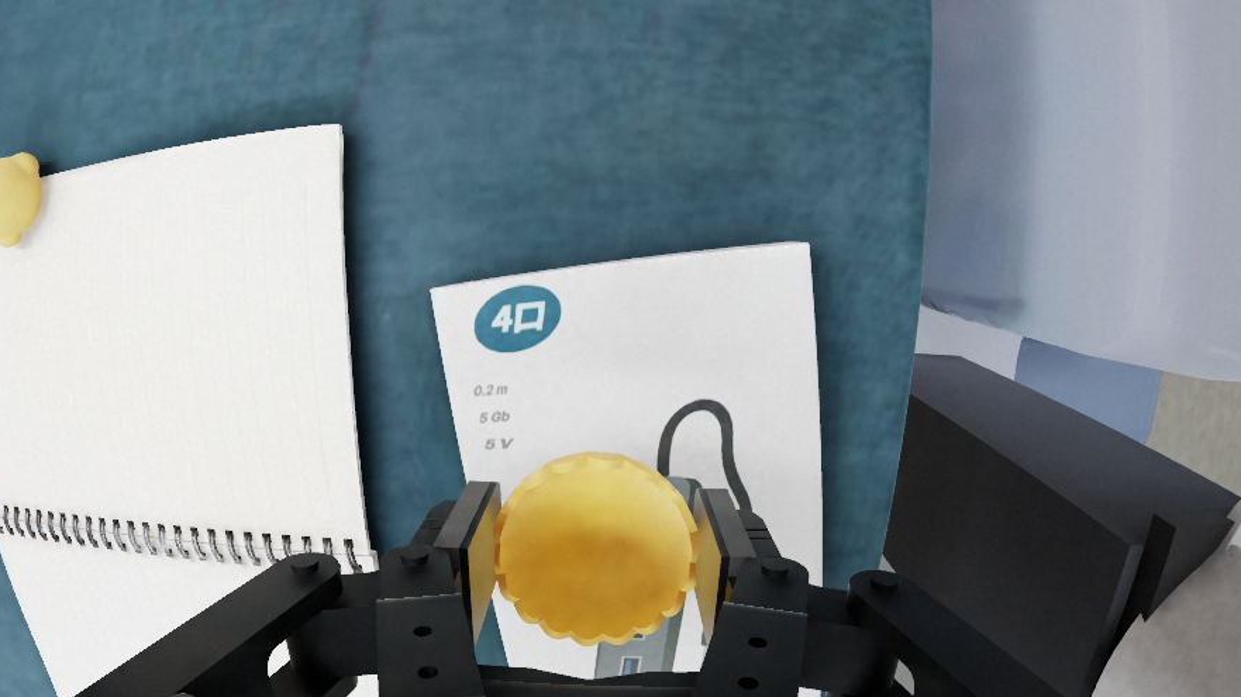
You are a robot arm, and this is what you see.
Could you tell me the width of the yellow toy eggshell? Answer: 4.5 centimeters
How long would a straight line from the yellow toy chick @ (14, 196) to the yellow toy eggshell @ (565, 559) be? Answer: 23.8 centimeters
